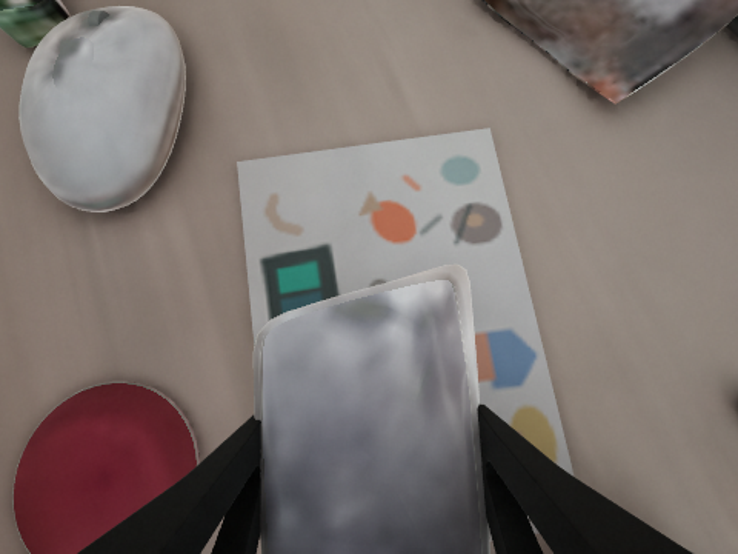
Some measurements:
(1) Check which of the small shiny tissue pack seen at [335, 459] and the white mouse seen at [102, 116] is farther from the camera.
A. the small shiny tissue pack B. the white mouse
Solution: B
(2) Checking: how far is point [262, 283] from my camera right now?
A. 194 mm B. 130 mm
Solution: A
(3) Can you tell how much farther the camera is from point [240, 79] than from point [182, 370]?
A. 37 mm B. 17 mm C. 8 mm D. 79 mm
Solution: A
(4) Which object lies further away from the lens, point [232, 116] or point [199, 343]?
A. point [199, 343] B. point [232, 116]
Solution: B
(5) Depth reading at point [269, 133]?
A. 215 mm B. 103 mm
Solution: A
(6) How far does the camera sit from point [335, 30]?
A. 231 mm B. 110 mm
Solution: A
